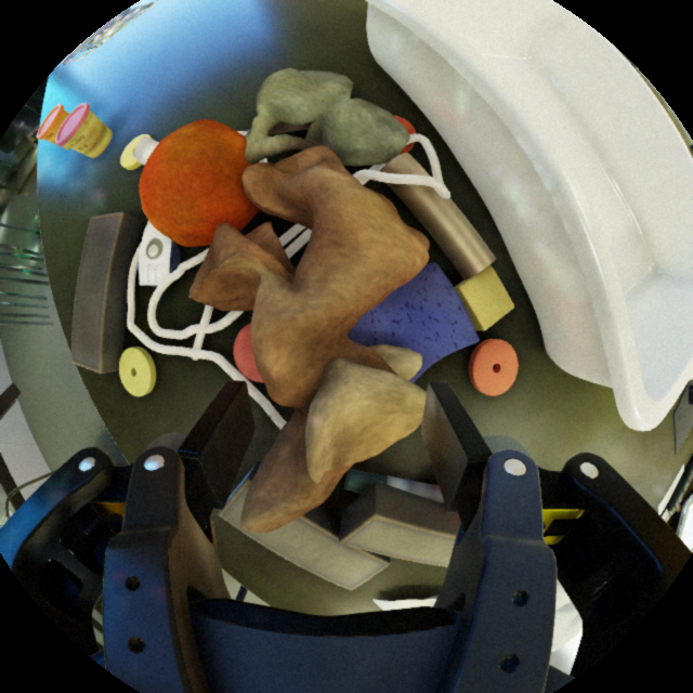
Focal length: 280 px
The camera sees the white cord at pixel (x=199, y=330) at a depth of 17 centimeters.
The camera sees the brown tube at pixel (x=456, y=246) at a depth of 15 centimeters.
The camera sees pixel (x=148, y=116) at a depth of 16 centimeters.
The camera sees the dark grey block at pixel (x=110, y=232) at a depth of 15 centimeters.
